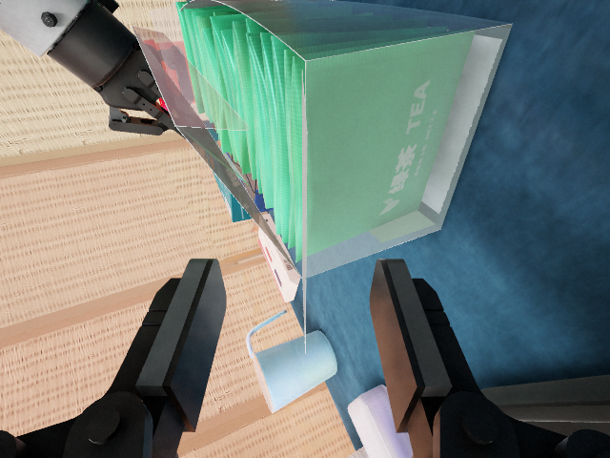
As for the light blue pitcher at x=279, y=380 and point x=378, y=302, the farther away is the light blue pitcher at x=279, y=380.
The camera sees the clear box at x=365, y=70 at a depth of 104 mm.
The Euclidean distance from the light blue pitcher at x=279, y=380 to the clear box at x=365, y=70 measures 384 mm.
Along the camera's viewing axis, point x=188, y=36 is 269 mm out.
Judging by eye, point x=156, y=91 is 374 mm from the camera.
